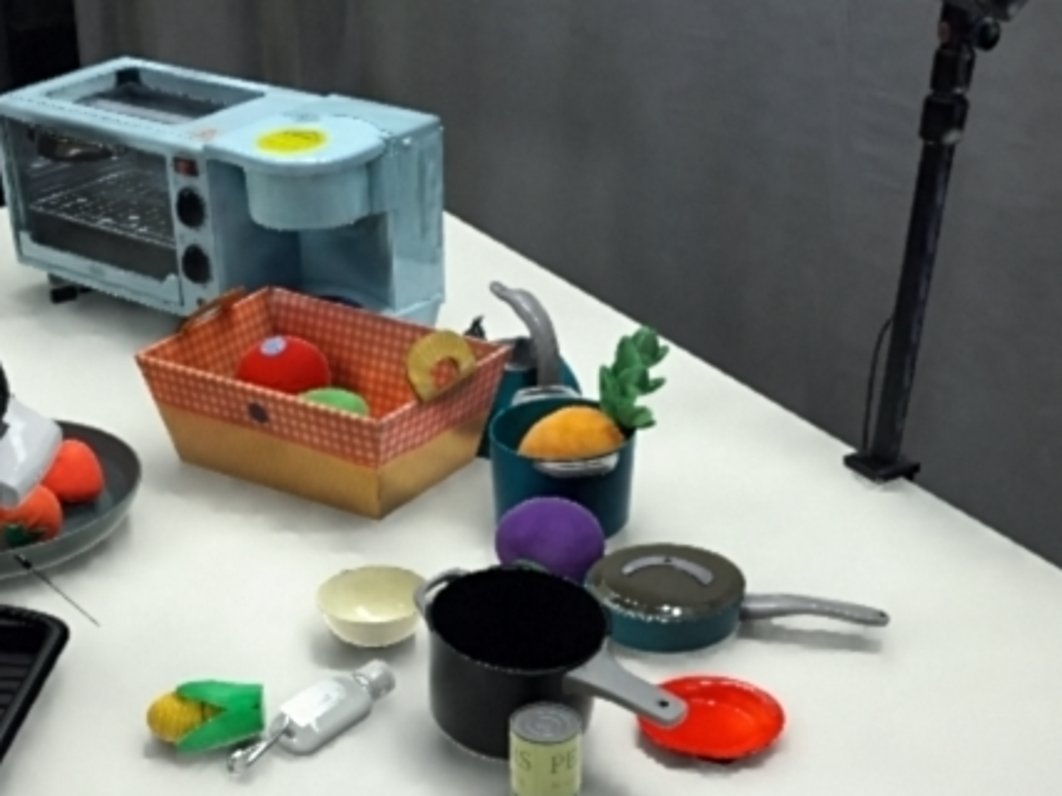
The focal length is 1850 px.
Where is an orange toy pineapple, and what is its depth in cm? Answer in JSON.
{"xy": [620, 384], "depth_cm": 140.2}
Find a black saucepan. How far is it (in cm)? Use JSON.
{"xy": [531, 657], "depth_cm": 125.1}
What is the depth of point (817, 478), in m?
1.506
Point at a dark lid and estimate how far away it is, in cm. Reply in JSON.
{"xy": [677, 575], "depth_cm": 130.6}
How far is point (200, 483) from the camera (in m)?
1.551
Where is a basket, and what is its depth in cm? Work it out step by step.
Pixel: (297, 444)
Edge pixels: (134, 355), (479, 441)
Size in pixels = √((479 − 134)² + (441 − 355)²) = 356 px
Physical size ≈ 29.4 cm
Distance from the camera = focal length × physical size / size in pixels = 1850 × 29.4 / 356 = 152.8 cm
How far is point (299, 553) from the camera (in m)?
1.438
